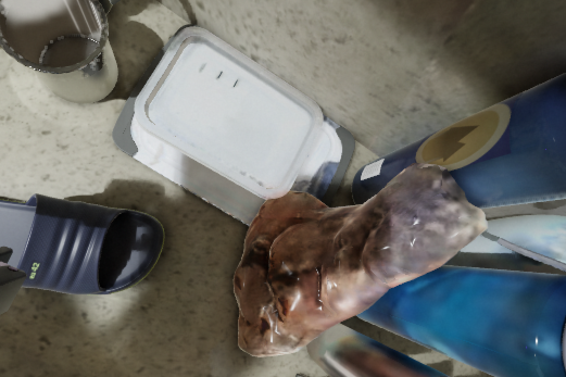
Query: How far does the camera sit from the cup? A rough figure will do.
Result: 0.35 m
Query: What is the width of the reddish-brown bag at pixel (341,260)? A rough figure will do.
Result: 0.16 m
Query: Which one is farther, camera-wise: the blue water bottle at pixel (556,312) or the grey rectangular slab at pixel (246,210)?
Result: The grey rectangular slab
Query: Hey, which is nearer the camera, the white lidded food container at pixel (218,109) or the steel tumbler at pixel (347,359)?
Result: The steel tumbler
